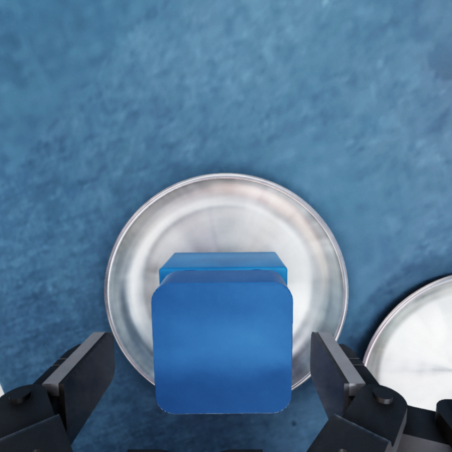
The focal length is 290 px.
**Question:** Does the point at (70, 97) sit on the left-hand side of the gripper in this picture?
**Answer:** yes

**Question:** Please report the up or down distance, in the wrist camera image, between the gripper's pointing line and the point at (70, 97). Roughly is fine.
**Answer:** The TCP, moving up or down in the tool frame to center on the point at (70, 97), needs to go 12 centimeters up.

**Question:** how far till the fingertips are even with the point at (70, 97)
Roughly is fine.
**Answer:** Ignoring sideways offset, the point at (70, 97) is ahead of the fingertips along the approach axis by 5 centimeters.

